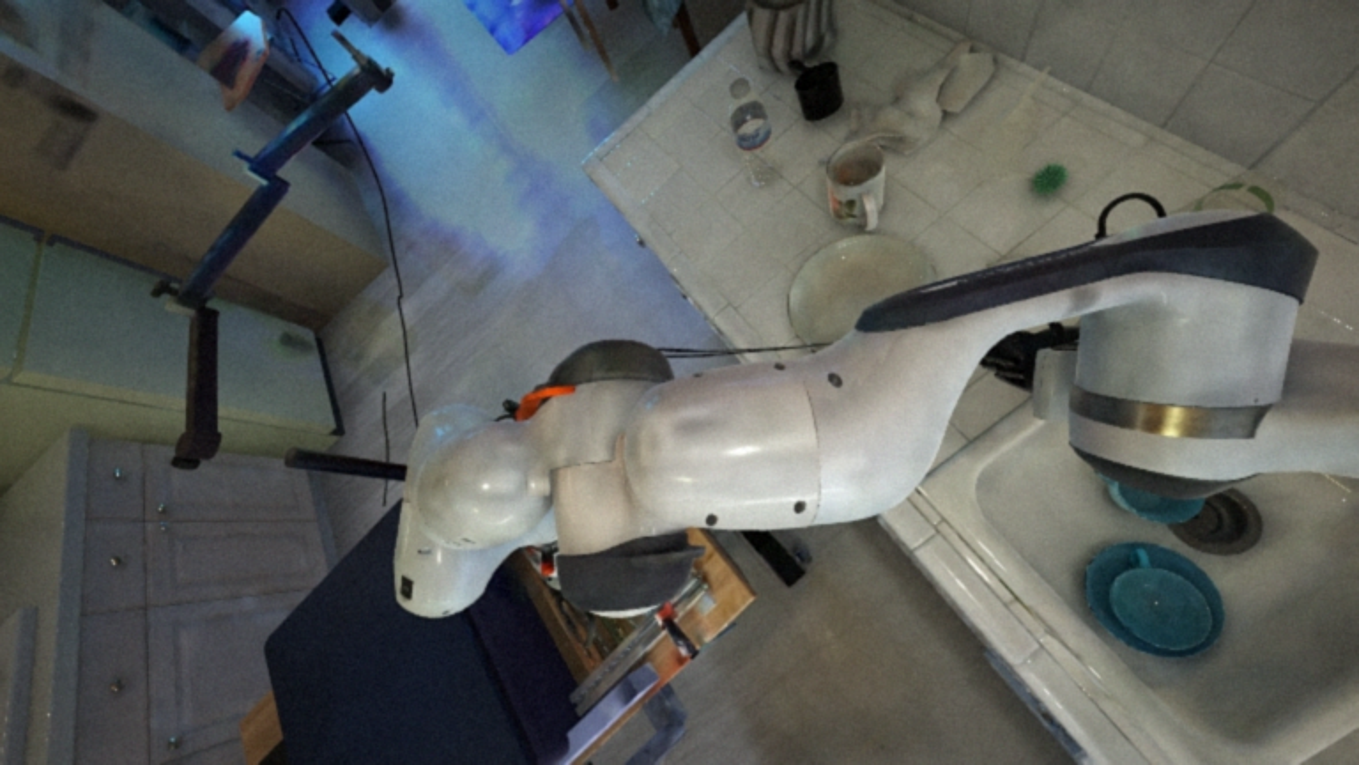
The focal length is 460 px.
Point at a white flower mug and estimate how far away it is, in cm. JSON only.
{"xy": [864, 195], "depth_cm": 68.0}
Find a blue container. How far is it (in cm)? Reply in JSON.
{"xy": [1168, 625], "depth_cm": 63.2}
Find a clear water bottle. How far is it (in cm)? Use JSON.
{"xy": [754, 110], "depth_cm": 71.0}
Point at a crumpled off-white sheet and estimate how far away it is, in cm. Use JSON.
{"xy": [968, 77], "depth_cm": 74.8}
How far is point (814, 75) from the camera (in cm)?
82.9
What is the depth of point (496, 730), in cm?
66.0
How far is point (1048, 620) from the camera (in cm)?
53.9
